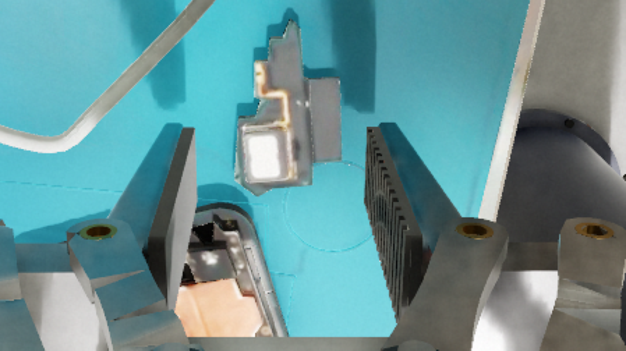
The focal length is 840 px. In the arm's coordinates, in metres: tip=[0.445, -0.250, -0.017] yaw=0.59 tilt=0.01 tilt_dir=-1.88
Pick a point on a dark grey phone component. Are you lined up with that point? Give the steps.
Dark grey phone component: at (308, 105)
Spot straight below the gripper: (280, 144)
Offset right in the picture ≈ 0.008 m
Offset up in the picture ≈ 0.009 m
Picture right, in the arm's axes = (cos(yaw), sin(yaw)) = (cos(0.59), sin(0.59)) = (0.831, 0.556)
Picture up, in the arm's axes = (-sin(yaw), cos(yaw)) = (-0.556, 0.831)
Move = offset right * picture right + offset up * picture up = 0.008 * (0.831, 0.556) + 0.009 * (-0.556, 0.831) = (0.002, 0.012) m
Target = tip + move = (0.445, -0.250) + (0.002, 0.012) = (0.447, -0.238) m
Length of the move = sqrt(0.002^2 + 0.012^2) = 0.012 m
Lined up (within 0.02 m)? 0.012 < 0.02, so yes
